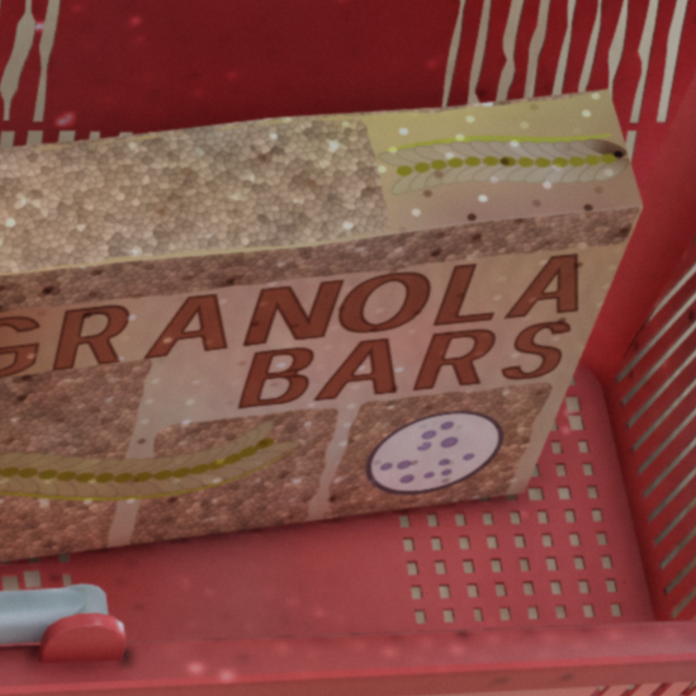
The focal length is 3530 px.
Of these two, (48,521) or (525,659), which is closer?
(525,659)

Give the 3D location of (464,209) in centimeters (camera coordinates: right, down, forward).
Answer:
(2.6, -3.1, 79.3)

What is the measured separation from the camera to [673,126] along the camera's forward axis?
0.878m

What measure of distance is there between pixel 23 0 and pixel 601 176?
0.456 feet

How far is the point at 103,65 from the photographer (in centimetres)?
83.1

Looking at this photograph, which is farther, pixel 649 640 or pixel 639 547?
pixel 639 547

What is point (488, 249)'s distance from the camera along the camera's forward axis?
80.1 cm

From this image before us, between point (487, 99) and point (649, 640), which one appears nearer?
point (649, 640)

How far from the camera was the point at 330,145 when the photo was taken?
79.6 centimetres

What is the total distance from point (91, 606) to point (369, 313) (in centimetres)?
14.6

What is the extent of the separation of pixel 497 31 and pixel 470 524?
0.426 ft

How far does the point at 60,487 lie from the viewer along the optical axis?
836 millimetres

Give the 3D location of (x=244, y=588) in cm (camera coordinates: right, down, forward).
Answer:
(-2.6, 5.9, 86.9)

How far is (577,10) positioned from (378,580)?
0.493 feet

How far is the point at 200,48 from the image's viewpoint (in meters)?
0.833

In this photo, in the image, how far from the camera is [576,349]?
33.34 inches

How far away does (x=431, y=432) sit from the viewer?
0.862 m
